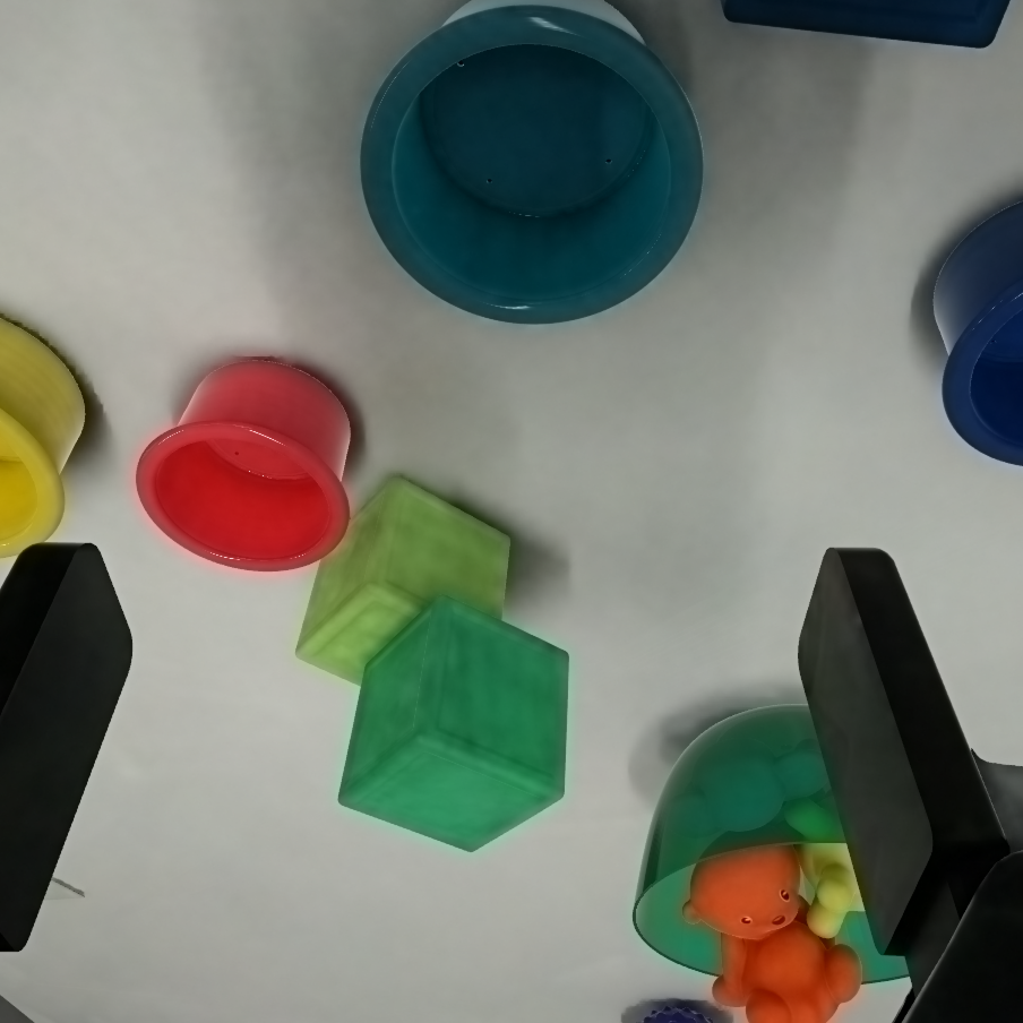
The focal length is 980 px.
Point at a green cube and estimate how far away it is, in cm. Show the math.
Position in the image: (473, 775)
Edge pixels: (425, 836), (504, 621)
Span in pixels = sqrt((504 - 425)^2 + (836 - 621)^2) = 229 px
True span: about 7.5 cm
Depth = focal length * true span / span in pixels = 980 * 7.5 / 229 = 32.1 cm
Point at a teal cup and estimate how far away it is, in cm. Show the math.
Position in the image: (558, 87)
Edge pixels: (427, 36), (637, 293)
Span in pixels = sqrt((637 - 427)^2 + (293 - 36)^2) = 332 px
True span: about 8.0 cm
Depth = focal length * true span / span in pixels = 980 * 8.0 / 332 = 23.6 cm
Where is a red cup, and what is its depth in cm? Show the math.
Position in the image: (242, 456)
Edge pixels: (241, 569), (244, 361)
Span in pixels = sqrt((244 - 241)^2 + (569 - 361)^2) = 208 px
True span: about 7.2 cm
Depth = focal length * true span / span in pixels = 980 * 7.2 / 208 = 33.9 cm
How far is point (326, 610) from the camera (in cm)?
35.0
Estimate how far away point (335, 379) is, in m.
0.336
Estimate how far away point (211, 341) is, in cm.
32.8
